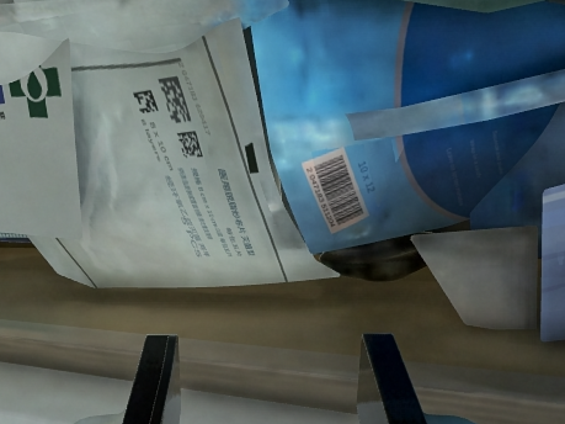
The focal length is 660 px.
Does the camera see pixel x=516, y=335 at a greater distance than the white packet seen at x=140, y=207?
No

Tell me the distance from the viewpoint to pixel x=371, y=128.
Roughly 21.1 centimetres

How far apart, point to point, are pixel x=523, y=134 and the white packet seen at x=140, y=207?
Roughly 13.8 centimetres

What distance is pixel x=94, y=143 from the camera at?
Roughly 24.5 centimetres

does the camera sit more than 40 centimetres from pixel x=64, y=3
No

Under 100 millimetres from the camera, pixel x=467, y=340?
No

